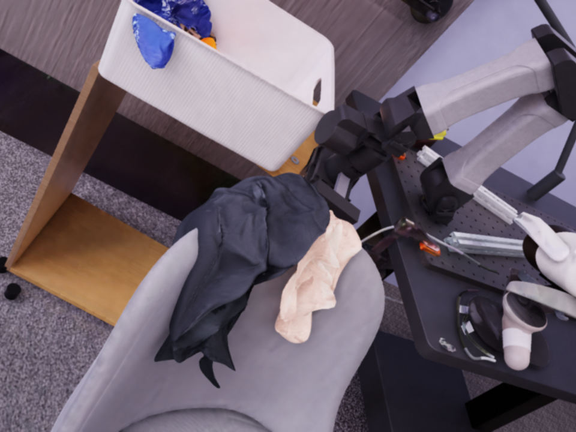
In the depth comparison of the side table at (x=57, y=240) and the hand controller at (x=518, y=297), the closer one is the hand controller.
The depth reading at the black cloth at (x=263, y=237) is 70.7 cm.
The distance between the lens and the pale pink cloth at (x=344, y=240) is 80.7 cm.
